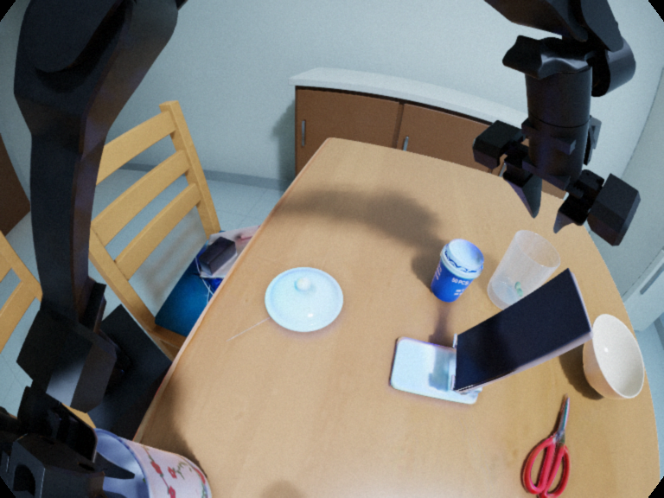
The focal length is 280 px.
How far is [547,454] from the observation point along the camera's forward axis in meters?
0.192

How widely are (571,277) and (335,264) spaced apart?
0.999 feet

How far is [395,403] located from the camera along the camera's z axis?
0.864 feet

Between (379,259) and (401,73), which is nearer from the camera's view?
(379,259)

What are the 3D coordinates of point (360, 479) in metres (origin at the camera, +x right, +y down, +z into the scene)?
(0.027, 0.223, 0.203)

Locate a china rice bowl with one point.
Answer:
[620,368]

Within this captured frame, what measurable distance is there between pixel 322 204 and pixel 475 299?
0.315 m

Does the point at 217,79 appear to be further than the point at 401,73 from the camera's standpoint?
Yes

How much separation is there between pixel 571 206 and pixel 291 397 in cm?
34.2

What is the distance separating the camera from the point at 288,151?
1.655 m

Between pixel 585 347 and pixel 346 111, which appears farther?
pixel 346 111

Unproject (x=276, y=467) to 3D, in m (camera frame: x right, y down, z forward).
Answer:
(-0.054, 0.212, 0.207)

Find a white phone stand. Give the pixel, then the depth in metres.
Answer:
[430,365], 0.290 metres

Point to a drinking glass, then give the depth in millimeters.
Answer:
[522,273], 303 millimeters

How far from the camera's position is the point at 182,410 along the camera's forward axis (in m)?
0.235

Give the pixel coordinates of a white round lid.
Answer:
(289, 306)

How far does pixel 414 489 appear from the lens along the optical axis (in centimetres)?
19.2

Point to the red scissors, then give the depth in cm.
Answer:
[545,475], 17.0 cm

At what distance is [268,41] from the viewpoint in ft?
3.892

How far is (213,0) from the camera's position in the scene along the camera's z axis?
1025 mm

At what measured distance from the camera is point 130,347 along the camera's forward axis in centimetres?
27.7

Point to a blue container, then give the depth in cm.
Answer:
(447, 283), 34.0 cm

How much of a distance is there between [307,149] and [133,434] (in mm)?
1168
